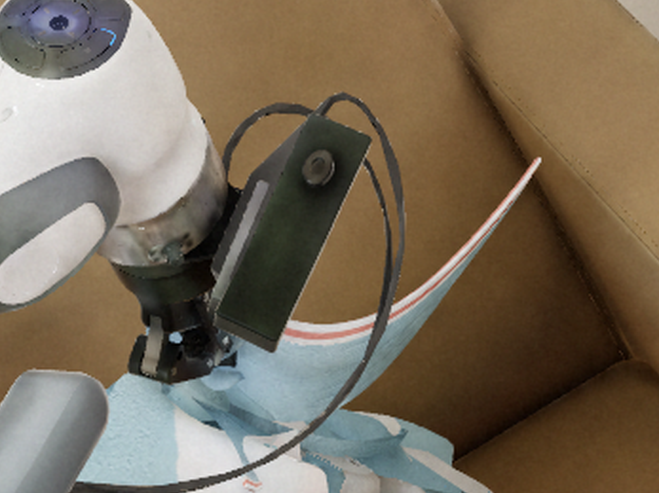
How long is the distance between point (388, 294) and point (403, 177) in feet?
1.523

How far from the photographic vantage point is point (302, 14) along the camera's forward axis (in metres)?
2.289

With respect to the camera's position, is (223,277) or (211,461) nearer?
(223,277)

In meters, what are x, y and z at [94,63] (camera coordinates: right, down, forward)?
(-0.117, -0.091, 1.681)

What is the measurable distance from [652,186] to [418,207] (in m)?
0.237

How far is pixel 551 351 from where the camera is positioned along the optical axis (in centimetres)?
241.6

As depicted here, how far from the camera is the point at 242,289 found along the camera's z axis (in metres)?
1.797

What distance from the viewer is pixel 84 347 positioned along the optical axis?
7.567 ft

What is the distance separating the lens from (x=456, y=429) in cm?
241.5

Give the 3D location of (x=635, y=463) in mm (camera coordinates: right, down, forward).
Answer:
(211, 150, 2334)

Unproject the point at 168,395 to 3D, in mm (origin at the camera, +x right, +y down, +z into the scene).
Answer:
(-96, 89, 2013)

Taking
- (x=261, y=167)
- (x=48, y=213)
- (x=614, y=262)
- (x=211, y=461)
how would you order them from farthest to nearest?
(x=614, y=262)
(x=211, y=461)
(x=261, y=167)
(x=48, y=213)

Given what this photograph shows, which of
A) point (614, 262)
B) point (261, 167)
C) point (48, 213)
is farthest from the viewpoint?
point (614, 262)

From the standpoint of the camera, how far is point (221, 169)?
1.823m

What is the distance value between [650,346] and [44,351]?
0.424 metres

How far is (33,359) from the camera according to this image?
2.301 meters

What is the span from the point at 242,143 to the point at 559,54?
0.223 metres

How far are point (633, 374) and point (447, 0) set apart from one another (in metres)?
0.298

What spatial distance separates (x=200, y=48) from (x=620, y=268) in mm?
319

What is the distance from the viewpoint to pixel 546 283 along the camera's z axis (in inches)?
94.21

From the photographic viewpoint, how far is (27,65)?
5.521 ft

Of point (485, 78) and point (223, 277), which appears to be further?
point (485, 78)

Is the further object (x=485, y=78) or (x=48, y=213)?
(x=485, y=78)
